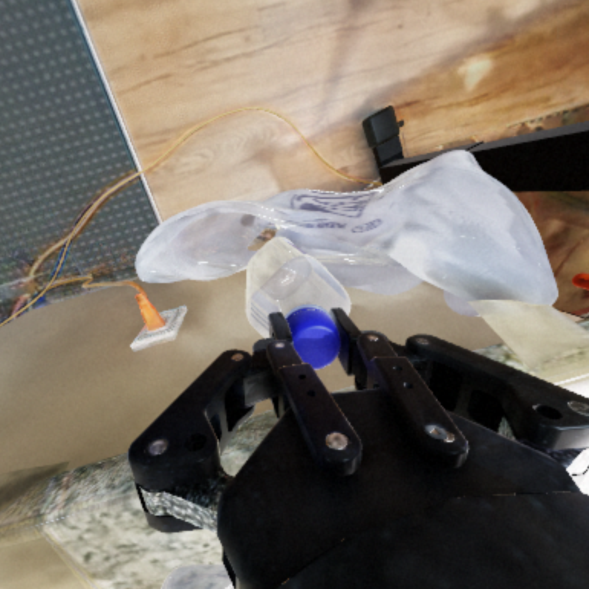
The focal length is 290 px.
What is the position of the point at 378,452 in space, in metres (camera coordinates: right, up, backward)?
(0.020, -0.042, -0.074)

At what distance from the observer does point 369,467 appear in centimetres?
7.0

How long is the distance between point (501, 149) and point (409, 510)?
1.987ft

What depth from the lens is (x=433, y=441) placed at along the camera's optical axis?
0.232 feet

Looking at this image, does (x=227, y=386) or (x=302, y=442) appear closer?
(x=302, y=442)

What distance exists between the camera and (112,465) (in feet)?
0.518

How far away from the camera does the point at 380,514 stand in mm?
59

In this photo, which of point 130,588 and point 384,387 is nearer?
point 384,387

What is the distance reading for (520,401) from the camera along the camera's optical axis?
9.2 centimetres

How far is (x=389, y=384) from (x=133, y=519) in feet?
0.538

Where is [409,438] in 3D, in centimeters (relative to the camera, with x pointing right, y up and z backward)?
(2.8, -3.8, -7.6)

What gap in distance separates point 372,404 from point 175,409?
0.203ft

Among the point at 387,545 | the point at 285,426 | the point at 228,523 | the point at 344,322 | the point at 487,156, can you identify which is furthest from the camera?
the point at 487,156

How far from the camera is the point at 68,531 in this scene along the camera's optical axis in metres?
0.137

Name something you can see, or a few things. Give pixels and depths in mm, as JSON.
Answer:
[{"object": "plastic bag", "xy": [456, 222], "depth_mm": 263}, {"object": "empty water bottle", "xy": [270, 286], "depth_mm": 182}]

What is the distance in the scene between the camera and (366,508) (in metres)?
0.060

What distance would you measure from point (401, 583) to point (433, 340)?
0.105 m

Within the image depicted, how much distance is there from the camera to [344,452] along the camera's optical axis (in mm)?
66
